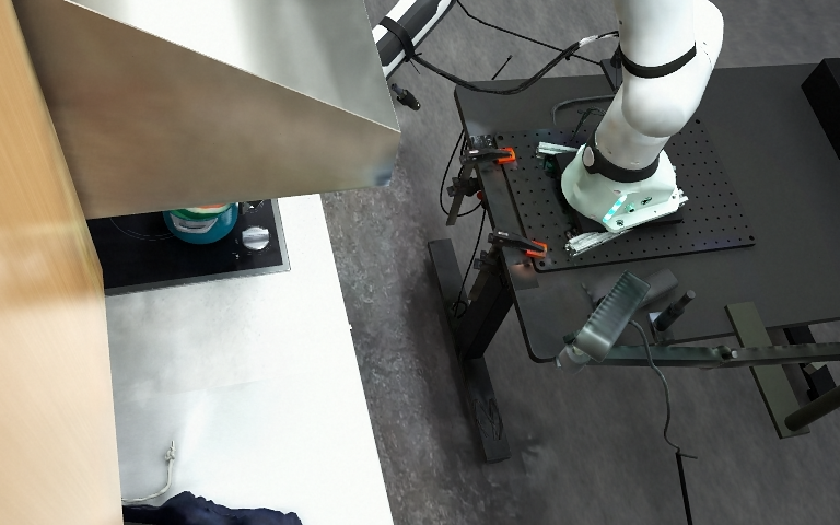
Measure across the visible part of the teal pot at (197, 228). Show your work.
Actual size ≈ 9.8 cm
Edges: (168, 229), (236, 221)
Size in the image = sqrt((236 - 168)^2 + (229 - 221)^2) = 68 px
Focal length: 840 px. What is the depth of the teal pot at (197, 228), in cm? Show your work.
Depth = focal length * actual size / size in the image = 840 * 9.8 / 68 = 121.1 cm
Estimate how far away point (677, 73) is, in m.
1.17
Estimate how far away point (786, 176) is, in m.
1.71
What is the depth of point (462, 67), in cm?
271.4
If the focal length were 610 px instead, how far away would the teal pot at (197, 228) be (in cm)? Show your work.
Depth = focal length * actual size / size in the image = 610 * 9.8 / 68 = 87.9 cm
